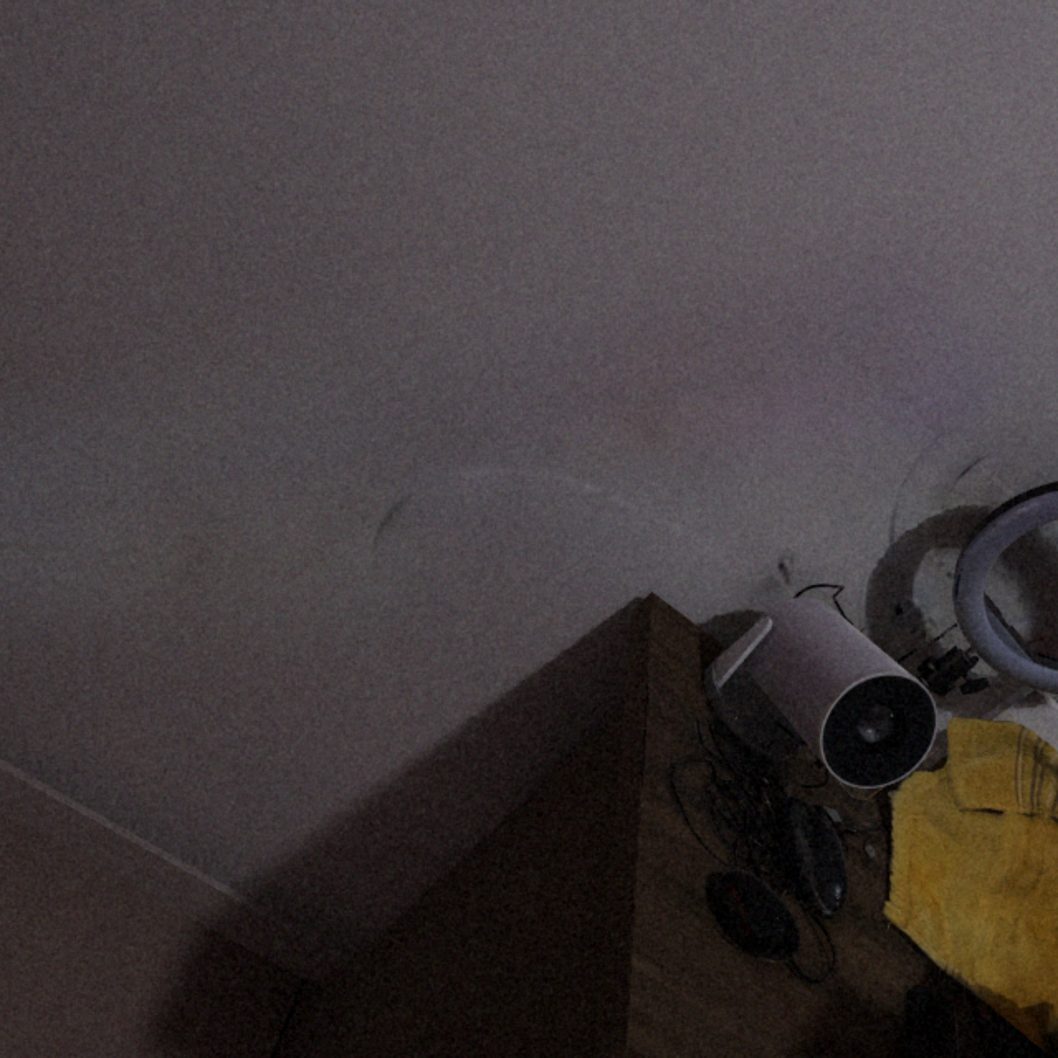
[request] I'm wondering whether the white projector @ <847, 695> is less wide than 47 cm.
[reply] Yes
